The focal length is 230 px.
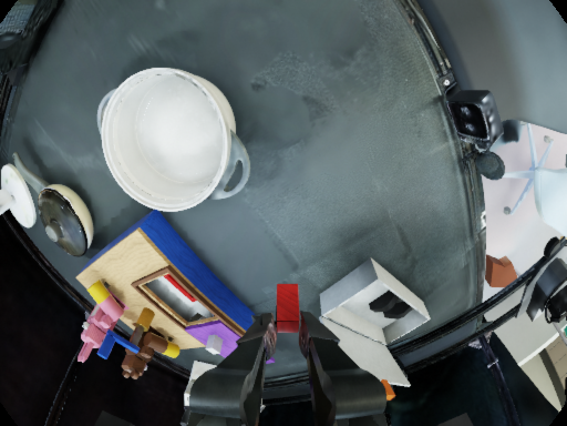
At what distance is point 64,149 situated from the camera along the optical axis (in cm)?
20.8

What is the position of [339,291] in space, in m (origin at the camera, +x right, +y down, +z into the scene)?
(0.072, 0.100, 0.283)

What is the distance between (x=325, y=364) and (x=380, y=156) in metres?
0.189

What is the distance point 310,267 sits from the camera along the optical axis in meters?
0.286

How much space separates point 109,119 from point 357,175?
232mm

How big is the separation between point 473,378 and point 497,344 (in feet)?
0.385

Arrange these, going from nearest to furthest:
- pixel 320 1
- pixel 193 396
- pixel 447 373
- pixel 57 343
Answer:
pixel 193 396 → pixel 320 1 → pixel 57 343 → pixel 447 373

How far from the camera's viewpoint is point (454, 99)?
158mm

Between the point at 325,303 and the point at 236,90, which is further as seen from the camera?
the point at 325,303

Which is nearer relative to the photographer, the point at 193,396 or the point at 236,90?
the point at 193,396

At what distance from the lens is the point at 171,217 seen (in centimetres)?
25.5

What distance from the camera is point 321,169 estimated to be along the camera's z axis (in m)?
0.220

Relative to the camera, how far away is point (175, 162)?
0.710 feet

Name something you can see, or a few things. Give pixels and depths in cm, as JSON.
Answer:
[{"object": "round cookware", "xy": [73, 240], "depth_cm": 22.9}, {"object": "wooden toy box", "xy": [169, 304], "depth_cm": 31.7}, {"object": "red block", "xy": [287, 296], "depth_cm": 14.1}, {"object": "round cooking pot", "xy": [144, 122], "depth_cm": 19.4}, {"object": "frying pan", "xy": [72, 198], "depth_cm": 21.8}]

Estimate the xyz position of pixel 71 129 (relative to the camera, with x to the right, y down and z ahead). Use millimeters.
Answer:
(-265, -105, 195)

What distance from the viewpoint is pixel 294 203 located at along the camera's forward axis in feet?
0.790

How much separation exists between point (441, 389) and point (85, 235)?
0.806 m

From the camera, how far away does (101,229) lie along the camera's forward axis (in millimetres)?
271
